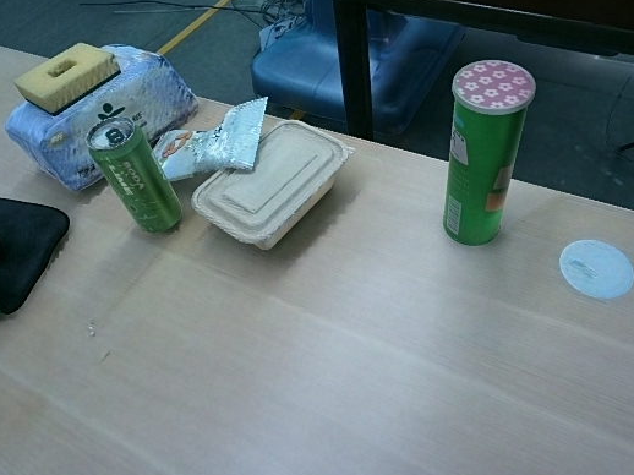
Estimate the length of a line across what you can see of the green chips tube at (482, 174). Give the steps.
True span ≈ 6.1 cm
Edge pixels: (448, 171), (510, 177)
Span in the image = √((510 − 448)² + (177 − 171)²) = 62 px
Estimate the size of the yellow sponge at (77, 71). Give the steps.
True span ≈ 11.6 cm
Edge pixels: (29, 101), (110, 52)
Span in the image = √((110 − 29)² + (101 − 52)²) = 95 px
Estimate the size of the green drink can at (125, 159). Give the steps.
True span ≈ 15.0 cm
Edge pixels: (103, 120), (165, 230)
Span in the image = √((165 − 103)² + (230 − 120)²) = 126 px
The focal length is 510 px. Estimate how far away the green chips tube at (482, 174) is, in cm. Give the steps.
Distance = focal length × true span / span in the image = 510 × 6.1 / 62 = 50.2 cm
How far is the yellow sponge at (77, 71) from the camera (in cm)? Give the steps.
Distance = focal length × true span / span in the image = 510 × 11.6 / 95 = 62.3 cm
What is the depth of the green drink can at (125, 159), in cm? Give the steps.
Distance = focal length × true span / span in the image = 510 × 15.0 / 126 = 60.7 cm
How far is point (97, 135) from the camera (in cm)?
54.4
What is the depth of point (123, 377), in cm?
51.3
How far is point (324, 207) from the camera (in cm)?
63.4
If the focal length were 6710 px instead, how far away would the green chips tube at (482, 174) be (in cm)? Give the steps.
Distance = focal length × true span / span in the image = 6710 × 6.1 / 62 = 660.2 cm
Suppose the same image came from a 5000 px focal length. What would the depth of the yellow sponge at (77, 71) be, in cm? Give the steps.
Distance = focal length × true span / span in the image = 5000 × 11.6 / 95 = 610.5 cm
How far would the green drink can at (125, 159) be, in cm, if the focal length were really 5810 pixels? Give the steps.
Distance = focal length × true span / span in the image = 5810 × 15.0 / 126 = 691.7 cm
